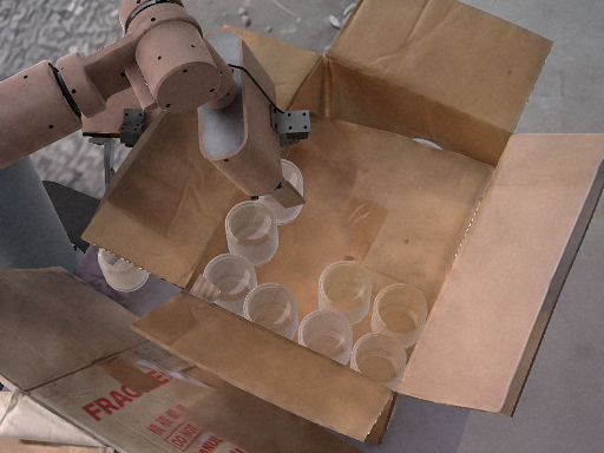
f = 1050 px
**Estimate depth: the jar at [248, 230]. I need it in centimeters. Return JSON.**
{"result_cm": 119.8}

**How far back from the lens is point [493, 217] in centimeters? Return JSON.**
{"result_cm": 117.2}

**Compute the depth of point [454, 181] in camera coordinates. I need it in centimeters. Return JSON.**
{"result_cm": 129.2}

